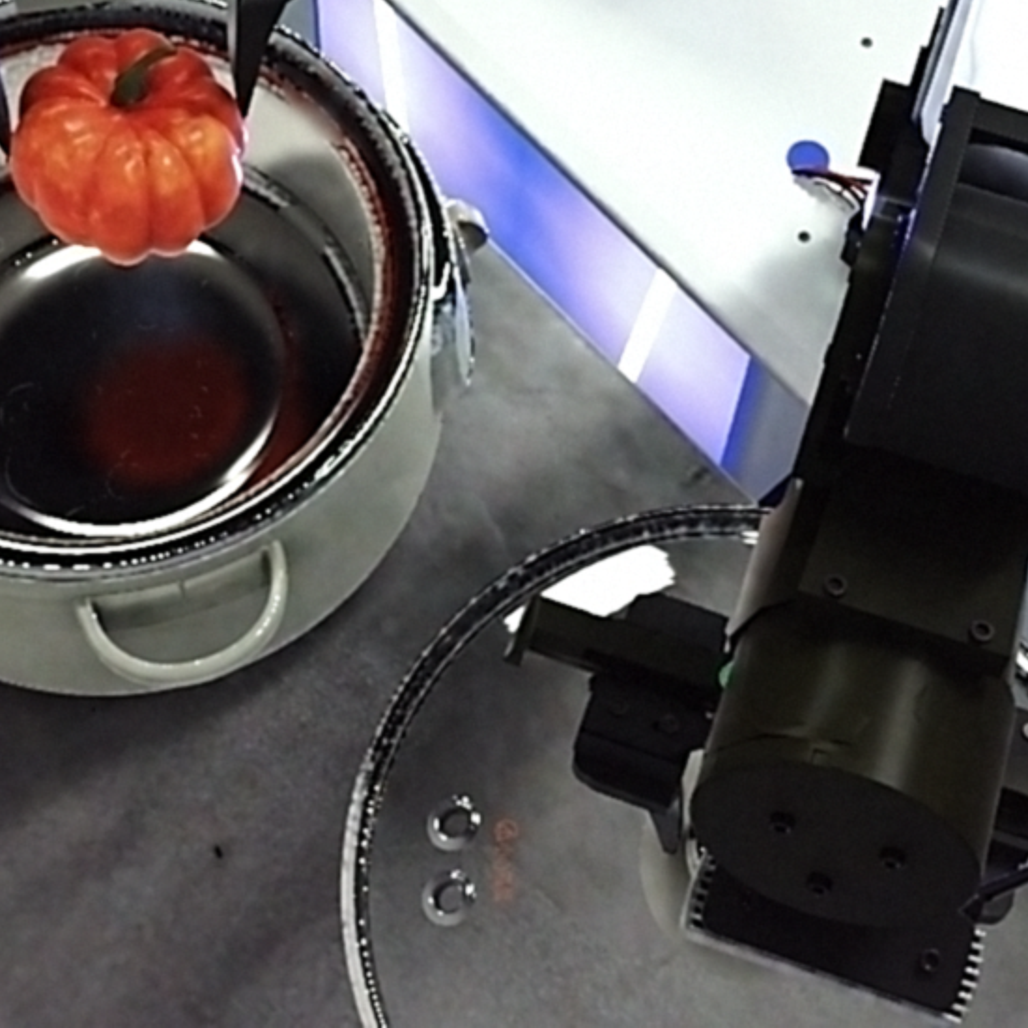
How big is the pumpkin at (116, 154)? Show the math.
Physical size ~ 7.6 cm
Opposite edges: (42, 218), (213, 72)
Size in the image = sqrt((213 - 42)**2 + (218 - 72)**2) = 225 px
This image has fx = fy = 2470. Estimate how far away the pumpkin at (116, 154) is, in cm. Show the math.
Distance from the camera = focal length * physical size / size in the image = 2470 * 7.6 / 225 = 83.4 cm
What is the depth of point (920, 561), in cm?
51.3
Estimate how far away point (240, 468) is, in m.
0.93
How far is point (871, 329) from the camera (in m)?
0.49
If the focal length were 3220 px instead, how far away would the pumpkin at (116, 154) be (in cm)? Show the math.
Distance from the camera = focal length * physical size / size in the image = 3220 * 7.6 / 225 = 108.8 cm
